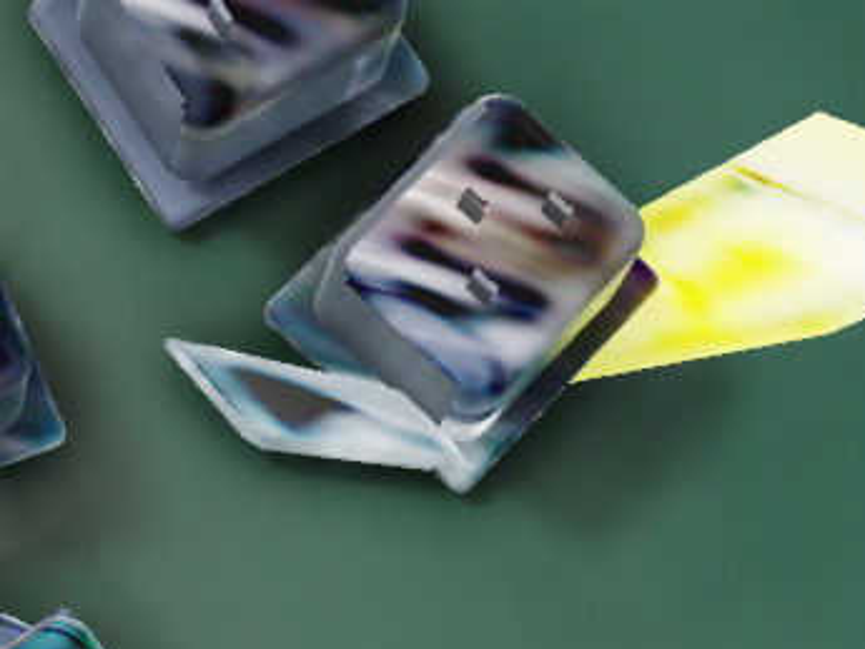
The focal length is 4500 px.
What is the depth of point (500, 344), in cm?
63.7
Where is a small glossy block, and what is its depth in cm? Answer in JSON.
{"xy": [485, 216], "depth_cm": 64.0}
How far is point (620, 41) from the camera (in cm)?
68.8
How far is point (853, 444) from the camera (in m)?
0.68
